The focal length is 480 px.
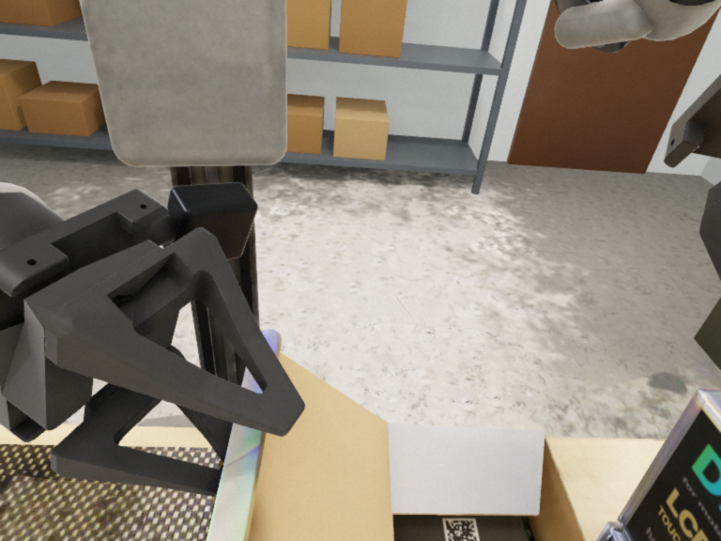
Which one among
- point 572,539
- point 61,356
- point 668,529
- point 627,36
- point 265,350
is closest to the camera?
point 61,356

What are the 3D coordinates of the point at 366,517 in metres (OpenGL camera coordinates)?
(0.003, -0.118, -0.231)

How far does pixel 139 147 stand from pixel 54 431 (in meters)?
0.257

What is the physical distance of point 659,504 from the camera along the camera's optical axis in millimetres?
225

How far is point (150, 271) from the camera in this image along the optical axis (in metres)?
0.165

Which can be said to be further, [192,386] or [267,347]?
[267,347]

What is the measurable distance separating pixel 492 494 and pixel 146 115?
1.366 feet

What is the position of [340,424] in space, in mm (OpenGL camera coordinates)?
(-11, -82, -258)

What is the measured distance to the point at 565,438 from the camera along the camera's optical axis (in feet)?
1.383

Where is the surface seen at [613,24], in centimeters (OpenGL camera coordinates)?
(19.6, 19.0, -37.5)

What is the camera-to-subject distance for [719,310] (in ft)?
5.509

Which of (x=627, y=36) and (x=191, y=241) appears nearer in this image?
(x=191, y=241)

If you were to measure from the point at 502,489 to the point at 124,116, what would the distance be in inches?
16.86

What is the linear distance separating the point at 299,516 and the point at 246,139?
37.0 cm

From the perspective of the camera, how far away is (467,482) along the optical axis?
0.264m

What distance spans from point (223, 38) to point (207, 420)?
0.341 meters

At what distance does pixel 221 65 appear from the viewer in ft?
1.419

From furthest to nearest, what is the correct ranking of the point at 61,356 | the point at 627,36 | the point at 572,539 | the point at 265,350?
the point at 627,36, the point at 572,539, the point at 265,350, the point at 61,356

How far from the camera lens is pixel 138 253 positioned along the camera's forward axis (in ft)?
0.543

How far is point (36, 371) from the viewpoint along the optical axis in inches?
6.38

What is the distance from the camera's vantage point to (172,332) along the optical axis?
231 mm

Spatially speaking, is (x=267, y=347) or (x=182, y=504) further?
(x=182, y=504)

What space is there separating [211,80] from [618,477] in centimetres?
48.7
